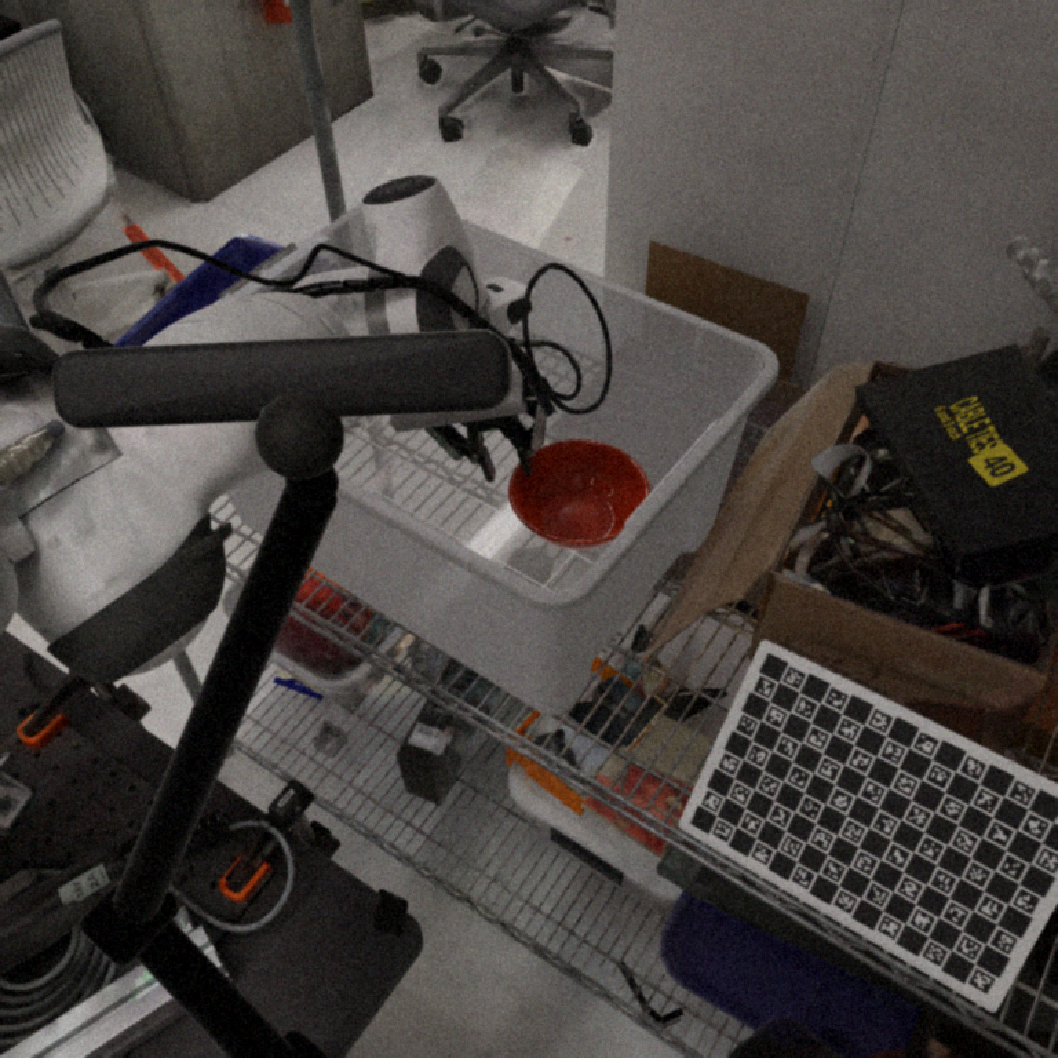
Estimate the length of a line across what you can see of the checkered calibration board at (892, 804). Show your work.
True size ≈ 19.9 cm
Opposite edges: (835, 920), (934, 722)
Size in pixels = sqrt((934 - 835)^2 + (920 - 722)^2) = 221 px
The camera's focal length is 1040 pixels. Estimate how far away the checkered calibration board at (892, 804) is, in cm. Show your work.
Depth = focal length * true size / size in pixels = 1040 * 19.9 / 221 = 93.6 cm
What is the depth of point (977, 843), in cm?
85.6
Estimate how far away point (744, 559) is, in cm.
92.8
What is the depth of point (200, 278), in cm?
132.8
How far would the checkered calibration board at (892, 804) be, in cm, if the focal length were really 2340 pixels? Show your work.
Depth = focal length * true size / size in pixels = 2340 * 19.9 / 221 = 210.7 cm
